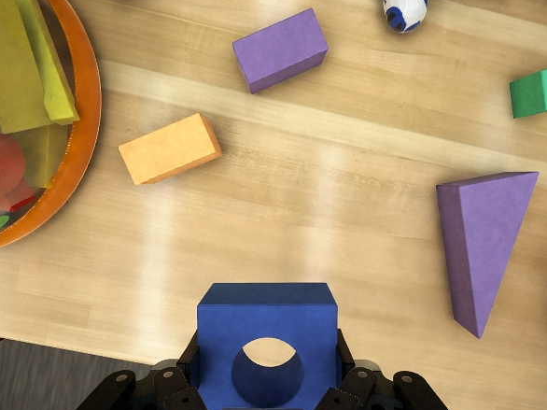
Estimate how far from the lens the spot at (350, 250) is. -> 11.8 inches
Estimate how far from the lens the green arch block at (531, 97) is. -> 10.3 inches
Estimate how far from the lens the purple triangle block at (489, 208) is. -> 10.1 inches
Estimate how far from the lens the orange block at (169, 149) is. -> 9.8 inches
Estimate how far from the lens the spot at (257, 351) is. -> 12.2 inches
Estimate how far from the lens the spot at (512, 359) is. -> 12.3 inches
